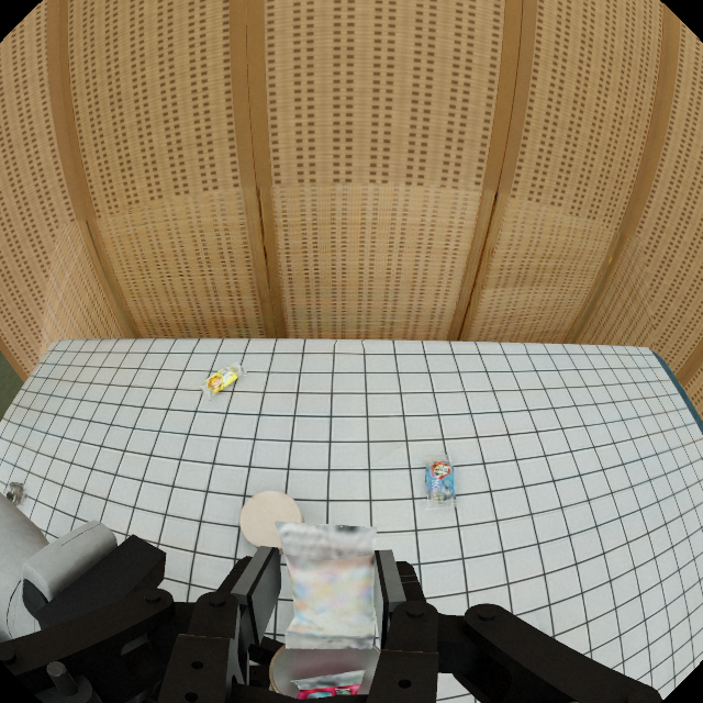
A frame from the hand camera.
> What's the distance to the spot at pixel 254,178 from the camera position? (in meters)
0.572 meters.
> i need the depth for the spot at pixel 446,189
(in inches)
22.9 inches.
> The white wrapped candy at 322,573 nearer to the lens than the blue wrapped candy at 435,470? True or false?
True.
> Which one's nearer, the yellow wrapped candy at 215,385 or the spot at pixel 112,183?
The yellow wrapped candy at 215,385.
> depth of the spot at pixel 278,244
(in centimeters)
68.4 centimeters.
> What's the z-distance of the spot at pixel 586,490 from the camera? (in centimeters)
31.5 centimeters.
